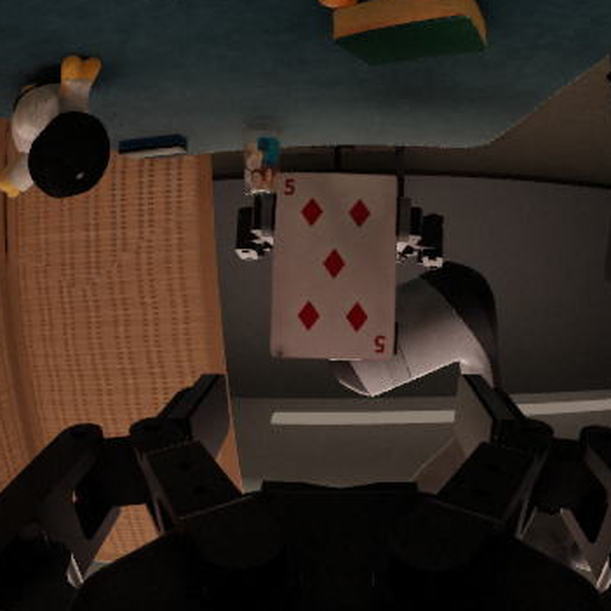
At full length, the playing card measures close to 87 millimeters.
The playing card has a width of 57 millimeters.
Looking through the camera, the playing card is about 206 millimeters away.
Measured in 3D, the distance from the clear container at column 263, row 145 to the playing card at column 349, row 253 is 520 millimeters.
